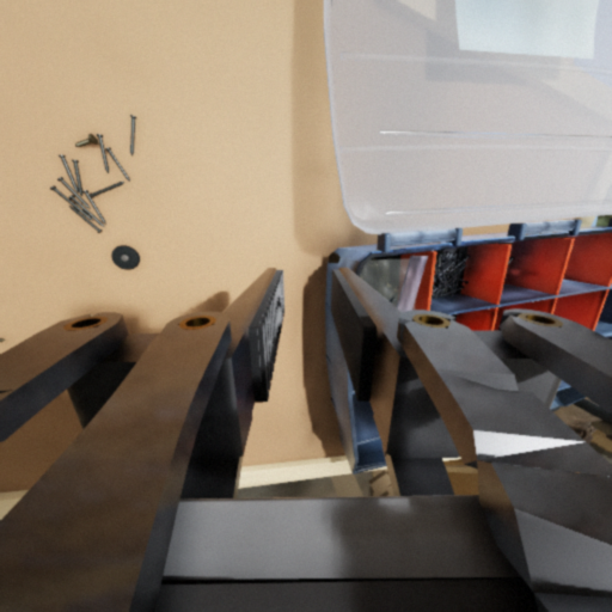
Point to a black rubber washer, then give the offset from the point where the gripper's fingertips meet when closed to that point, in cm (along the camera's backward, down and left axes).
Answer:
[129, 261], offset (-4.5, -2.2, 11.4)

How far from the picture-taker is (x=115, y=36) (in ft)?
0.424

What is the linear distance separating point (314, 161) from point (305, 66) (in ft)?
0.173

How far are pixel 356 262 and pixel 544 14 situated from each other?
21.0 cm

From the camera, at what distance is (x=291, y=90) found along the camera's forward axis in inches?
6.19

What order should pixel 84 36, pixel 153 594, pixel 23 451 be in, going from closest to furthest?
1. pixel 153 594
2. pixel 84 36
3. pixel 23 451

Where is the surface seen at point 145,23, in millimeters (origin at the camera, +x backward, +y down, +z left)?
(-131, -148, 84)

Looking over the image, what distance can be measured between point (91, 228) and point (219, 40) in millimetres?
132

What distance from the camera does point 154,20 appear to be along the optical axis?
13.1cm

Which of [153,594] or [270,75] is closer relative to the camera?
[153,594]

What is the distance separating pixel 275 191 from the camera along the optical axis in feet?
0.567

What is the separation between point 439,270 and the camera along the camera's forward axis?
0.636 feet

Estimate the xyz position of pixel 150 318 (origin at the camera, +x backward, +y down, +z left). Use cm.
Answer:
(-17.6, 0.9, 11.0)

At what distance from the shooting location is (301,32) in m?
0.150

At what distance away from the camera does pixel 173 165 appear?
0.501ft

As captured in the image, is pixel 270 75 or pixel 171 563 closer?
pixel 171 563

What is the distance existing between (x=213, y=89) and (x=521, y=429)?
0.657 ft

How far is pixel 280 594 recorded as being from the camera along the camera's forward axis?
1.5 centimetres

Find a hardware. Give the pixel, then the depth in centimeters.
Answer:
(458,258), 19.7 centimeters
